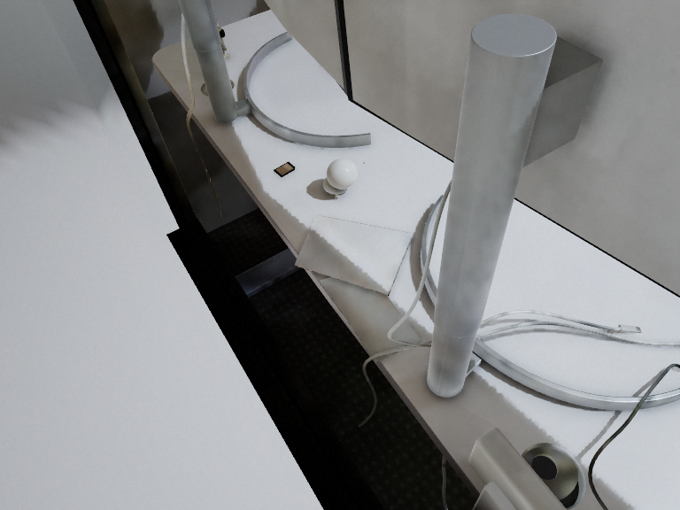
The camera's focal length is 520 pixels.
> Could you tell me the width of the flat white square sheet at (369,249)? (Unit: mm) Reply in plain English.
150 mm
